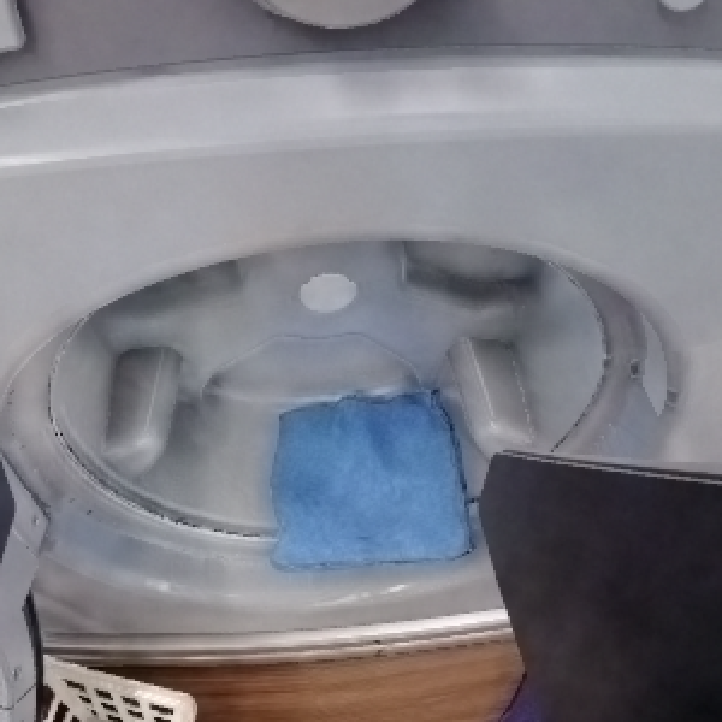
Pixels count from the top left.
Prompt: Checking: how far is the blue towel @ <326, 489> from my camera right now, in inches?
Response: 15.3 in.

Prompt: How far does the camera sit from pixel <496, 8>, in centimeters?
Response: 14.1 cm.

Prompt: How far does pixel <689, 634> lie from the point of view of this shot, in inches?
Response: 2.0 in.

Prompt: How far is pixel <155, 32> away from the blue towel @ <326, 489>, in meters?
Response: 0.289 m.

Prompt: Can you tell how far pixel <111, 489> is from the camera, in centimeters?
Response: 32.7 cm.

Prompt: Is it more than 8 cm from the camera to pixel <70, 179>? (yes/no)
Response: Yes.

